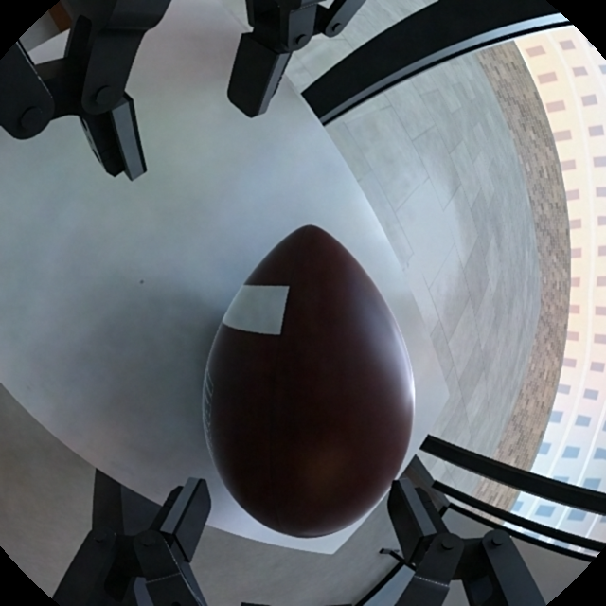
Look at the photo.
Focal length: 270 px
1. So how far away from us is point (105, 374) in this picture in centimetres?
16.5 centimeters.
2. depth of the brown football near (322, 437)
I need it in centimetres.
10.9 centimeters.
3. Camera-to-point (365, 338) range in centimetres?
12.6 centimeters.
